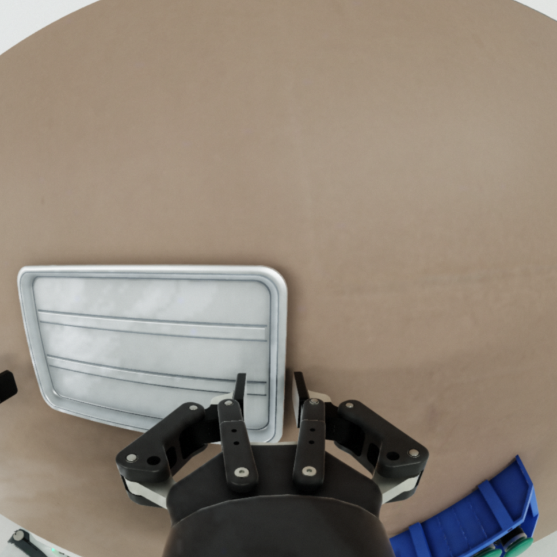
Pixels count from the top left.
(1) which way in the cam pic up or down so the jaws face the surface at column 55, row 69
Solution: up
(2) which way in the cam pic up or down so the jaws face the surface at column 268, row 2
Solution: up
(3) which way in the cam pic up or down so the jaws face the surface at column 78, row 299
Solution: up
(4) Tell me whether the jaws would still fall short of the surface at column 268, row 2 once pushed 2.2 cm along their axis.
Solution: no
(5) Is the surface at column 78, row 299 right of the gripper or left of it?
Solution: left
(6) Identify whether the surface at column 55, row 69 is left or right of the gripper in the image.
Solution: left
